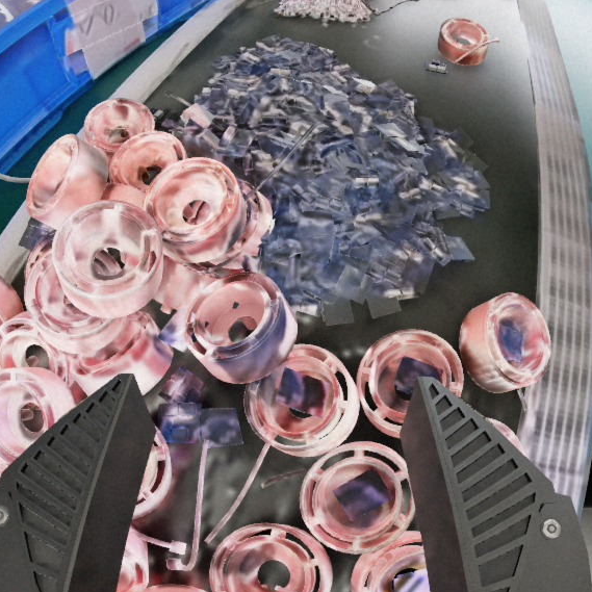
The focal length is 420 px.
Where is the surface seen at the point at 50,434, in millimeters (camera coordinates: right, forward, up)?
(-60, 86, -36)

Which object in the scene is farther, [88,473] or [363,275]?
[363,275]

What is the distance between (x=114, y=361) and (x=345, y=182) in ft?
0.60

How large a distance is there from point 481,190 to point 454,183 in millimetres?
23

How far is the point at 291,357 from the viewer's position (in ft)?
0.69

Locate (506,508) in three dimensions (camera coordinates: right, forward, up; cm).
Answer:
(4.4, 7.3, -4.6)

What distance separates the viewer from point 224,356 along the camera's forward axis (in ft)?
0.66

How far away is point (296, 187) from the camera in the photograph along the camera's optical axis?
0.856 ft

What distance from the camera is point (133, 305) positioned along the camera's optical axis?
19.0cm

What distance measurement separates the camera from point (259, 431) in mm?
198

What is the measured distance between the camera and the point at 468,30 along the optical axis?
0.36 meters

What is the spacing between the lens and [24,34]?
9.77 inches

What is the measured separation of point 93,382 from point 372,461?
141 millimetres

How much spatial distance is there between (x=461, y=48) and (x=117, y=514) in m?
0.45

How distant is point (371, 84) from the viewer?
340 millimetres

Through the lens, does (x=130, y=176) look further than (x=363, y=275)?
Yes
